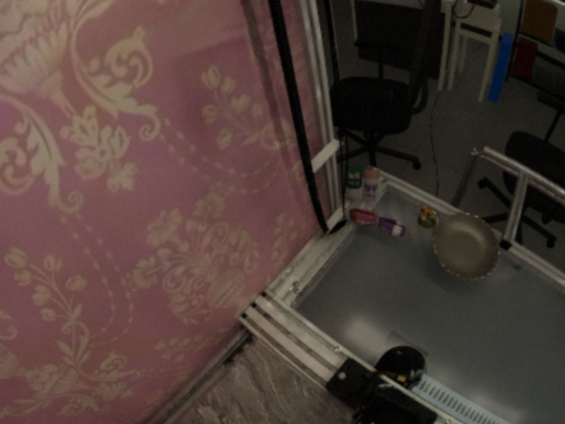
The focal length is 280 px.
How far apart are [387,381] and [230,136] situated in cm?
46.3

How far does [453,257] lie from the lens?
19.29 inches

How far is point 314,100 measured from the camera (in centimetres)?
38.5

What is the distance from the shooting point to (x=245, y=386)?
0.44m

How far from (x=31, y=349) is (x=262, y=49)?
0.45 metres

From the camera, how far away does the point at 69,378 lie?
0.26 m

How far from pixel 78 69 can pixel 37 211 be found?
0.12 m

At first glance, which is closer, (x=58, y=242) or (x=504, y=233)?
(x=58, y=242)

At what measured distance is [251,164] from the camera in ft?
1.19

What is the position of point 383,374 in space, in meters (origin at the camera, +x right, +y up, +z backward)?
(0.174, -0.283, -0.402)

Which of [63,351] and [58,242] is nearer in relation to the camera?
[58,242]

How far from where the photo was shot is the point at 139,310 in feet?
1.05

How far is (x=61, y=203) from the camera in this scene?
0.19m

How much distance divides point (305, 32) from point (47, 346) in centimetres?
50.0

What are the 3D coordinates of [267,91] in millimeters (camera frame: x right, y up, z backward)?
(-19, 148, -318)

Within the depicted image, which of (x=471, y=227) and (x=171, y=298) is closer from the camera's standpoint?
(x=171, y=298)

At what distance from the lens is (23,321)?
186 millimetres
